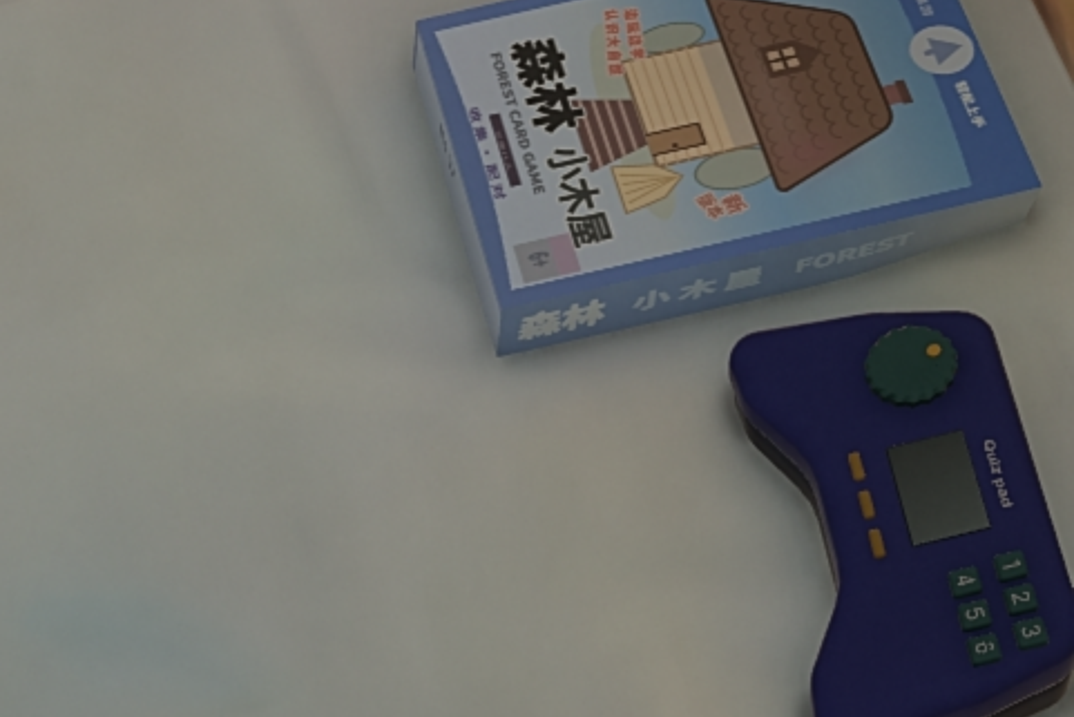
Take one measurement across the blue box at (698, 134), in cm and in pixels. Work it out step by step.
Real span ~ 19.1 cm
Endpoints: (448, 191), (989, 69)
Apparent span = sqrt((989 - 448)**2 + (191 - 69)**2) = 555 px
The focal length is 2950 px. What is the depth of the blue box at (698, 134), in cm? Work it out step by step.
Depth = focal length * real span / apparent span = 2950 * 19.1 / 555 = 101.5 cm
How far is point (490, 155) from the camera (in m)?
1.027
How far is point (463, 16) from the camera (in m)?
1.065
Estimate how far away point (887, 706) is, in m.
0.877
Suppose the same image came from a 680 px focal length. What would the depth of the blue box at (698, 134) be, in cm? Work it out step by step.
Depth = focal length * real span / apparent span = 680 * 19.1 / 555 = 23.4 cm
